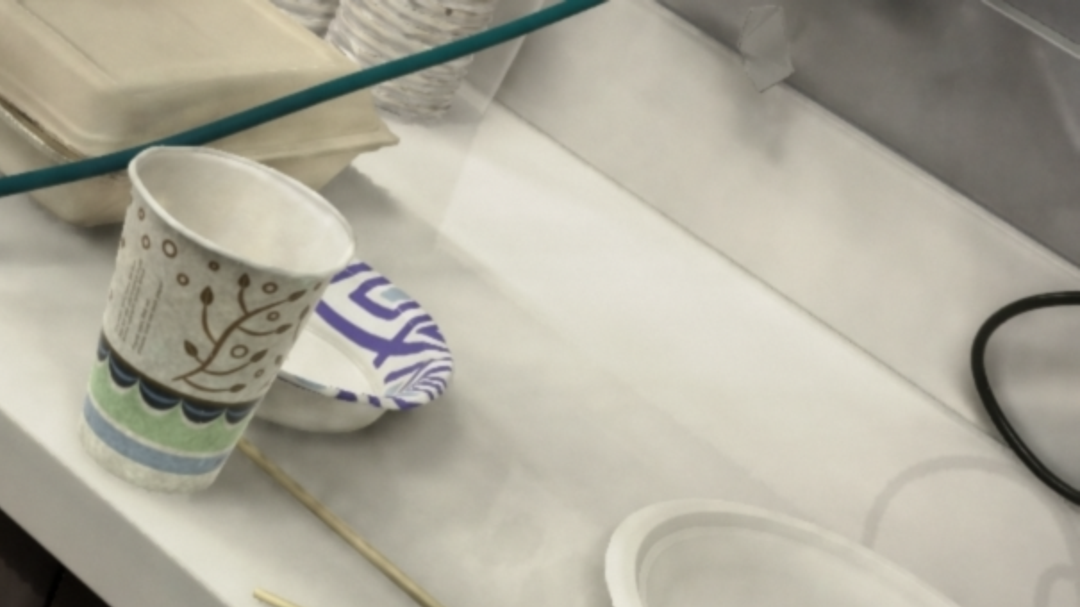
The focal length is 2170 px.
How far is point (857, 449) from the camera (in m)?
1.163
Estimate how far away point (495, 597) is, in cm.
89.0
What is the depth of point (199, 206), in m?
0.864
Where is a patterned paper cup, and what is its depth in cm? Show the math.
Location: (206, 322)
Opposite edges: (89, 454), (267, 168)
Size in the image = √((267 - 89)² + (454 - 168)²) = 337 px
Physical size ≈ 13.4 cm
Depth = focal length · physical size / size in the image = 2170 · 13.4 / 337 = 86.3 cm
